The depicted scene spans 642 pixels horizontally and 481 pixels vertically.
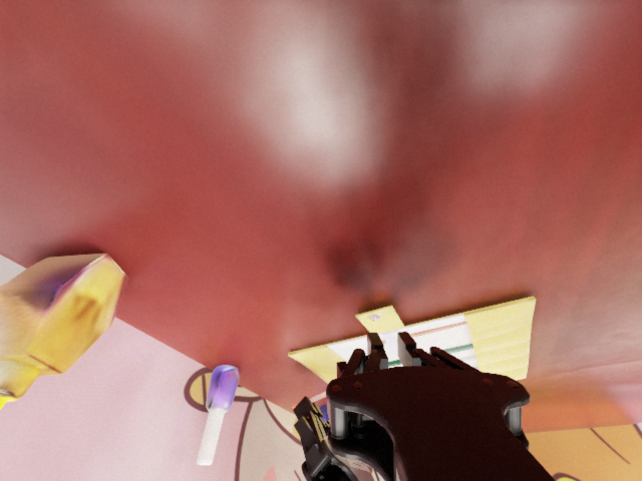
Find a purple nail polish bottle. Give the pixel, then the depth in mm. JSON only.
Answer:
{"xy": [223, 399], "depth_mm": 267}

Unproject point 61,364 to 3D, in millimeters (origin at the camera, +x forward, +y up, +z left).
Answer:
(137, -67, 140)

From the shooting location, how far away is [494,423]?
94mm

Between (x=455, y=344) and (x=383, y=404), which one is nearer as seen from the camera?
(x=383, y=404)

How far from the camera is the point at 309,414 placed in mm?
237

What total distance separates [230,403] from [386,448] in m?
0.222

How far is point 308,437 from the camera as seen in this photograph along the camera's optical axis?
0.699 ft

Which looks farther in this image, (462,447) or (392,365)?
(392,365)

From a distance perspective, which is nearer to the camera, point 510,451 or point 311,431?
point 510,451

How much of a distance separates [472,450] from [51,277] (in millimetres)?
221

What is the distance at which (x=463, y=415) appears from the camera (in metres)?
0.098

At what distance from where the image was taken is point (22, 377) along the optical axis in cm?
12.3

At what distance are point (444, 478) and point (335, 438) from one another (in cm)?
5.4

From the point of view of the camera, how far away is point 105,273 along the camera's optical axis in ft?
0.546

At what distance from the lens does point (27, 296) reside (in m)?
0.138

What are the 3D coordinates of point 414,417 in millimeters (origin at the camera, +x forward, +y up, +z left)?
(98, -68, -36)

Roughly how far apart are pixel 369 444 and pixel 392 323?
0.118 m

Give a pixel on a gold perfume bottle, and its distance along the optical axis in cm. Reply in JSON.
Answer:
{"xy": [54, 300], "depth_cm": 13.6}

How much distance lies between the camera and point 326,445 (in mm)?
195
